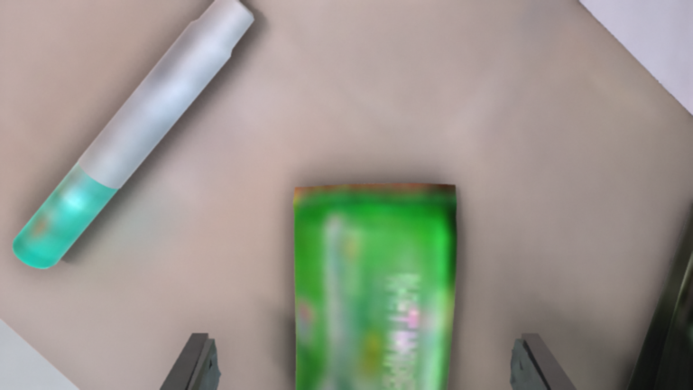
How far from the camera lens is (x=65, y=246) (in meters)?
0.160

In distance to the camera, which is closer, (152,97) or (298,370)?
(152,97)

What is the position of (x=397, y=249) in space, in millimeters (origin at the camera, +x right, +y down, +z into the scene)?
(16, 17, 156)

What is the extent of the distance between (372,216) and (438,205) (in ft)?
0.070

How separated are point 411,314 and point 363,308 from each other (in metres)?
0.015

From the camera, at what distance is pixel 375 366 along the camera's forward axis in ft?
0.536

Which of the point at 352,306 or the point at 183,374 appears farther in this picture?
the point at 352,306

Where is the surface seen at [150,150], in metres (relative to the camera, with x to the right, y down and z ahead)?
(-0.061, -0.014, 0.157)

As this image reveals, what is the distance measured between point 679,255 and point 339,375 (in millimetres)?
117

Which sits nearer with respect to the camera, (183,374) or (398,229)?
(183,374)

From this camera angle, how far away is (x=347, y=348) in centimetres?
16.4

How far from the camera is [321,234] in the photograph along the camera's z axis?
0.519 ft

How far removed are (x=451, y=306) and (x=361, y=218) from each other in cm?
4.0

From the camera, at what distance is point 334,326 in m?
0.163

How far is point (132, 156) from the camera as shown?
0.504 feet

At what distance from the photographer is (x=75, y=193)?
15.3 centimetres

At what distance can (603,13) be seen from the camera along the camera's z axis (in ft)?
0.518
